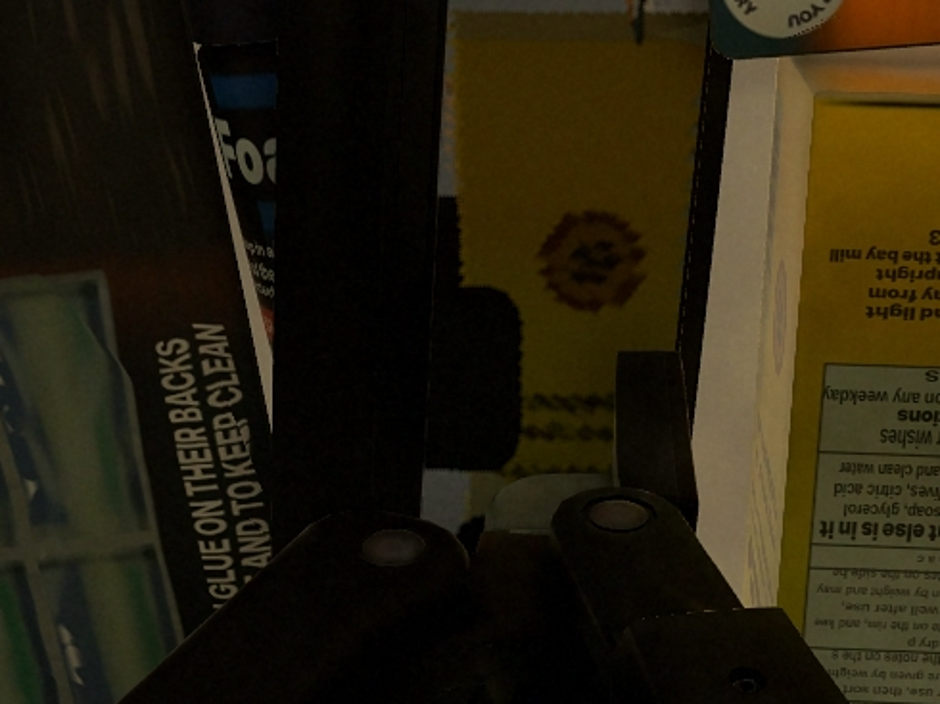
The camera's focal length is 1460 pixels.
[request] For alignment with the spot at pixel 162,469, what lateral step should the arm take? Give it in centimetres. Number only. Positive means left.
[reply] 8.5
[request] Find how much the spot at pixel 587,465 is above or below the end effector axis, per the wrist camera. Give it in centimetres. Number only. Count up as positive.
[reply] -0.8
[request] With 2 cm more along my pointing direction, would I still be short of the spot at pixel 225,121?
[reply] no
